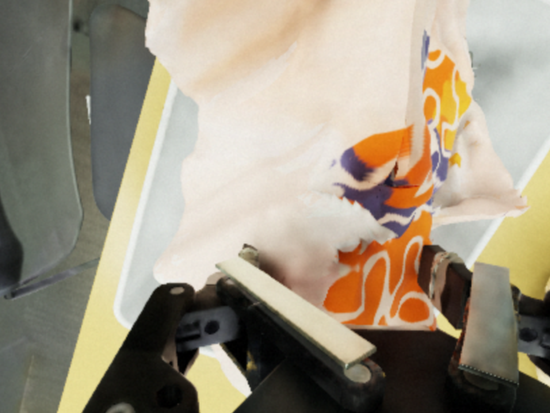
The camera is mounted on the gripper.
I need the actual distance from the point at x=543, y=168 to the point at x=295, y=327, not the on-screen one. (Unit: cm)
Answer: 49.2 cm
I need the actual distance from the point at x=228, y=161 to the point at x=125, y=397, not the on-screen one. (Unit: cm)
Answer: 12.7 cm
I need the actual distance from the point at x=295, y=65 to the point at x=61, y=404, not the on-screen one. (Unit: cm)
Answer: 69.3 cm
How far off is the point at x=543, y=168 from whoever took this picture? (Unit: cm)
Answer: 42.8 cm
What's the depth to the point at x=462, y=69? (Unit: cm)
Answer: 17.5 cm
